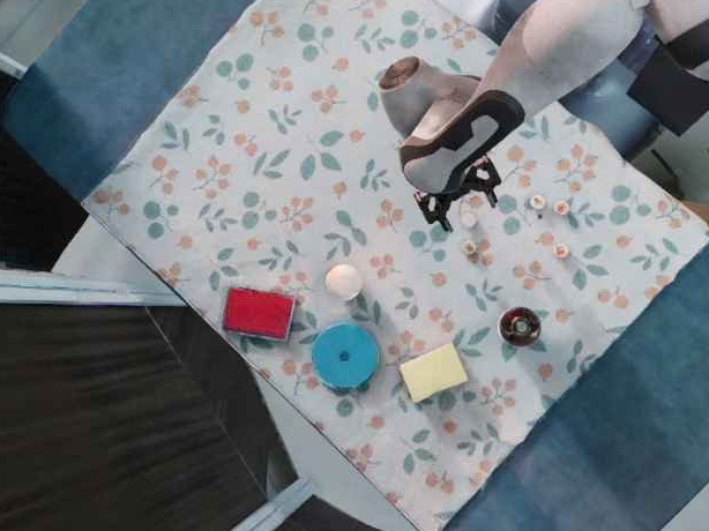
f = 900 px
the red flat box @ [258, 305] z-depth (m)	1.61
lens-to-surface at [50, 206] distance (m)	2.09
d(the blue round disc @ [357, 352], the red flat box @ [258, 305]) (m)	0.20
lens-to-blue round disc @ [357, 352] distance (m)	1.58
